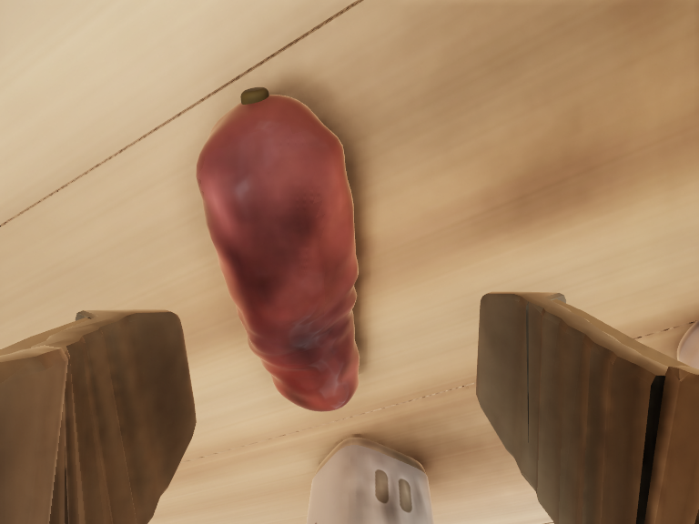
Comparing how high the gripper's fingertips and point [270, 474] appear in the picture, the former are higher.
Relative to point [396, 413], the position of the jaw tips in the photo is higher.
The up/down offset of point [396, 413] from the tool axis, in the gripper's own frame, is 8 centimetres down.
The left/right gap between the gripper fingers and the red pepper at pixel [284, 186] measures 1 centimetre left.
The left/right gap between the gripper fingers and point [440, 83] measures 3 centimetres right.
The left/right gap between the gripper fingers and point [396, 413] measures 3 centimetres right.
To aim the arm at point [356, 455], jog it 1 centimetre right and 10 centimetres down.
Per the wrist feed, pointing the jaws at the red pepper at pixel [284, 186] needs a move up.
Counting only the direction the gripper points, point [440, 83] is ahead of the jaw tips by 4 centimetres.
